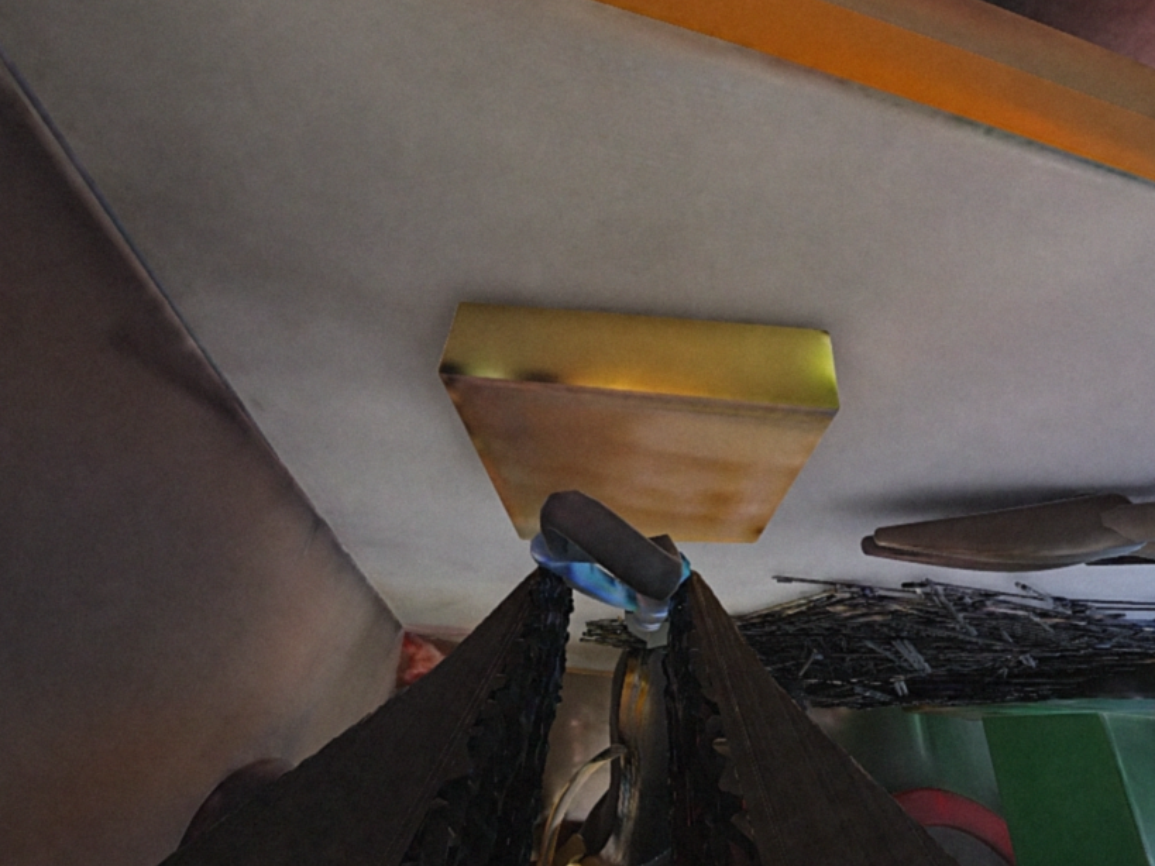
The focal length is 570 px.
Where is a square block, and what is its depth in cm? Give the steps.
Location: (726, 413)
Opposite edges: (459, 418), (817, 445)
Apparent size = sqrt((817 - 459)^2 + (445 - 418)^2) = 359 px
Physical size ≈ 6.7 cm
Distance = focal length * physical size / apparent size = 570 * 6.7 / 359 = 10.6 cm
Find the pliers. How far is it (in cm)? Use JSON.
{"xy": [1138, 532], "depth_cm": 14.6}
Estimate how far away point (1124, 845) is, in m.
0.367
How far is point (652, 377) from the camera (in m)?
0.097
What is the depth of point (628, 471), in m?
0.120
